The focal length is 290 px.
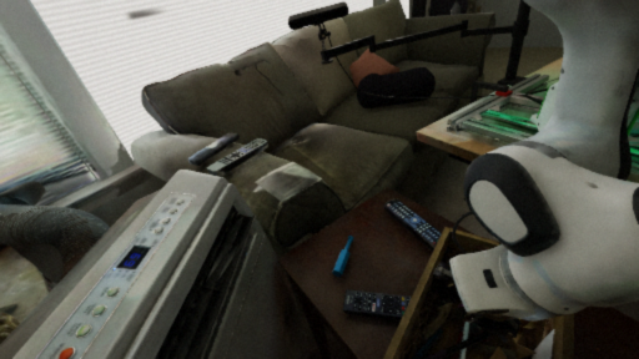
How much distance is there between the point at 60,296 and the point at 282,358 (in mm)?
467

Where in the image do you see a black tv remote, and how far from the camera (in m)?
(414, 221), 0.692 m

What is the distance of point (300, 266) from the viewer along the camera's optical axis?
673 mm

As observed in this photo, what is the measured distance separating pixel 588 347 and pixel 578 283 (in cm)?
33.5

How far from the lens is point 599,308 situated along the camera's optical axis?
499 mm

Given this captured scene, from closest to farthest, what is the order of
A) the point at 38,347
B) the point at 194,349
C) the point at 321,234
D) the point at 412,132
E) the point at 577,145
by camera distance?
the point at 577,145 → the point at 38,347 → the point at 194,349 → the point at 321,234 → the point at 412,132

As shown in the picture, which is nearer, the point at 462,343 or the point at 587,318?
the point at 462,343

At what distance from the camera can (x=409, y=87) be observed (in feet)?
5.07

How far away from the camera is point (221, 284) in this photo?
47.9 centimetres

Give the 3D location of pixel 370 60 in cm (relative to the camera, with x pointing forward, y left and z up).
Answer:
(183.7, -32.6, 76.8)

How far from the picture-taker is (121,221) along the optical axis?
1.867ft

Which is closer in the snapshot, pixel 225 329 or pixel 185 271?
pixel 185 271

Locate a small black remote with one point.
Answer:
(357, 298)

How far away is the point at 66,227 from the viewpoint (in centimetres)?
84.2

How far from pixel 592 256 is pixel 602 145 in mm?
137

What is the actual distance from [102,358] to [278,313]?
420 mm

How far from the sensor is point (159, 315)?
1.205 feet

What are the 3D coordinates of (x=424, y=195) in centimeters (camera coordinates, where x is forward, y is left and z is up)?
(165.1, -61.1, -9.0)

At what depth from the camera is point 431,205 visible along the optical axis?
5.175 feet
